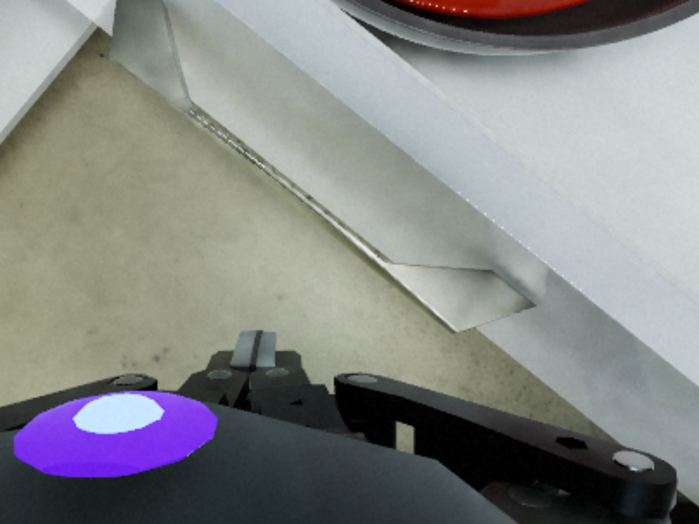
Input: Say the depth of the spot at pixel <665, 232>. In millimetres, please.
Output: I'd say 331 millimetres.
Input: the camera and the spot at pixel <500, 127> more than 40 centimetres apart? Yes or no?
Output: No
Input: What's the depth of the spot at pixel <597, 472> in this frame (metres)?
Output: Approximately 0.085 metres.
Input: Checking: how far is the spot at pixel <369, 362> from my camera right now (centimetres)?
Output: About 86.7 centimetres from the camera.
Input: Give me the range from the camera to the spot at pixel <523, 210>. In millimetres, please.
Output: It's roughly 170 millimetres from the lens.
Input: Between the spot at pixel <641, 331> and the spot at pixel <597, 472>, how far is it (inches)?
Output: The distance is about 3.9 inches.
